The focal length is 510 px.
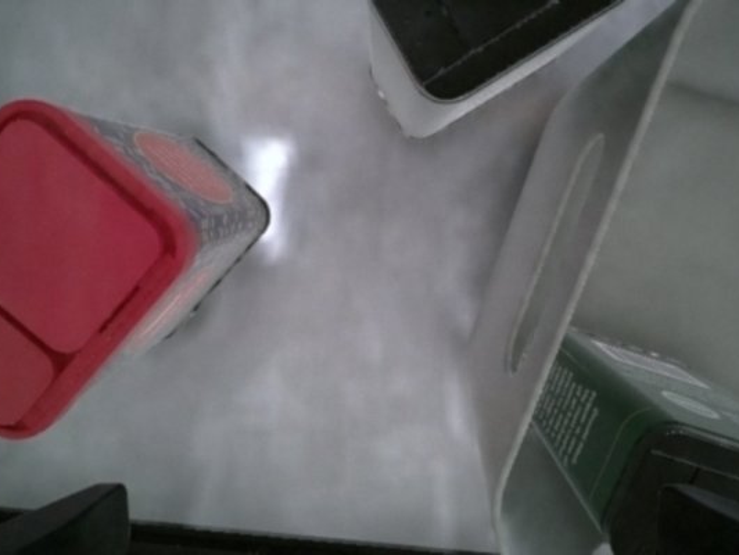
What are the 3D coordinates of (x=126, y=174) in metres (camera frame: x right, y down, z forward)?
(-0.048, -0.020, 0.100)

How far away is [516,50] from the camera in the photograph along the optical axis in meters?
0.092

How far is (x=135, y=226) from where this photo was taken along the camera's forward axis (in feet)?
0.327

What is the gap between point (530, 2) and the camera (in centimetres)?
9.1

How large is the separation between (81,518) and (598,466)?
0.104 m

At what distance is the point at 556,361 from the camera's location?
156 mm

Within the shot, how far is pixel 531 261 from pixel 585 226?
0.104ft

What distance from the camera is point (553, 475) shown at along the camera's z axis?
0.159 metres

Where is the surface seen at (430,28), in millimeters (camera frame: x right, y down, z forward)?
(11, -44, 92)

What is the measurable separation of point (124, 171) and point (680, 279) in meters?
0.174

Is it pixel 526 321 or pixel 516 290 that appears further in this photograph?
pixel 526 321

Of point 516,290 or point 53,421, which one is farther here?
point 516,290

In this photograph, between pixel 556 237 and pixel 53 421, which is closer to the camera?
pixel 53 421

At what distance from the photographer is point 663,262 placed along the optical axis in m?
0.177

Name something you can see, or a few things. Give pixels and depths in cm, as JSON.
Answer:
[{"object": "red lidded tin", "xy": [76, 244], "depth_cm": 10.1}]

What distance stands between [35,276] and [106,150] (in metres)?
0.029

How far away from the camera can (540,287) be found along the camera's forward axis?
180 mm

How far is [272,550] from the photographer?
201 mm
